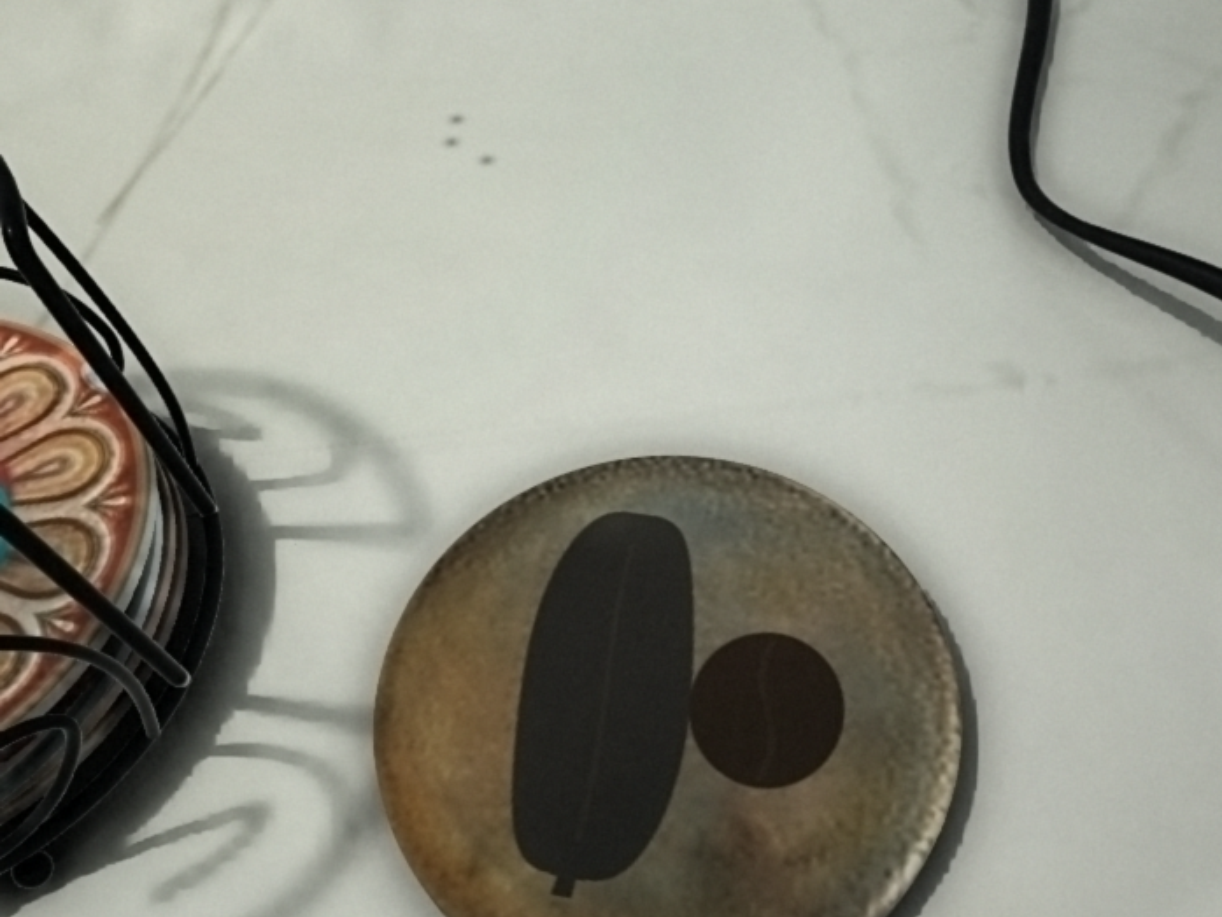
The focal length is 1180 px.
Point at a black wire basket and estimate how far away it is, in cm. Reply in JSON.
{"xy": [32, 547], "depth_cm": 16.2}
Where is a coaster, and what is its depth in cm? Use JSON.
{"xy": [151, 612], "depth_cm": 20.4}
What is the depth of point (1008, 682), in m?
0.21
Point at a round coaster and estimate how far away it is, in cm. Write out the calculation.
Pixel: (719, 637)
Edges: (414, 590), (918, 874)
Size in the image = sqrt((918 - 414)^2 + (874 - 590)^2) = 579 px
True size: about 10.0 cm
Distance = focal length * true size / size in the image = 1180 * 10.0 / 579 = 20.4 cm
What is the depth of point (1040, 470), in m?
0.24
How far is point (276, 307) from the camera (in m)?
0.27
